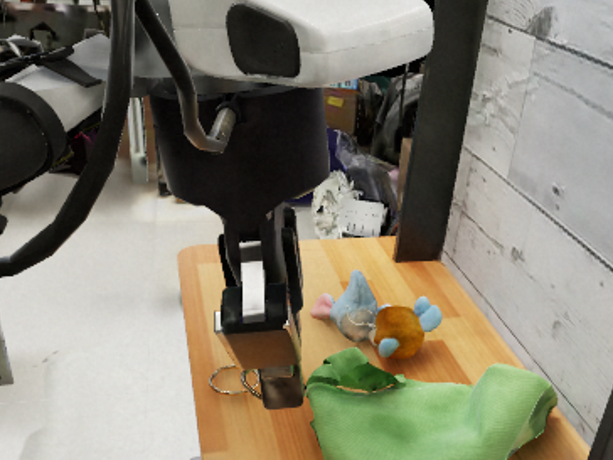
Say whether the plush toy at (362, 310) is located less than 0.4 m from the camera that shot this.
No
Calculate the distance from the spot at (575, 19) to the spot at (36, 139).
Approximately 0.352 m
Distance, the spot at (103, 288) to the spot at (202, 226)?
Approximately 0.425 m
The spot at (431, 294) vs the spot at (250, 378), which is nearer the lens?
The spot at (250, 378)
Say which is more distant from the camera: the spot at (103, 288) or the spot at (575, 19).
The spot at (103, 288)
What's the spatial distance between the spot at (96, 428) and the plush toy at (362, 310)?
Approximately 0.914 m
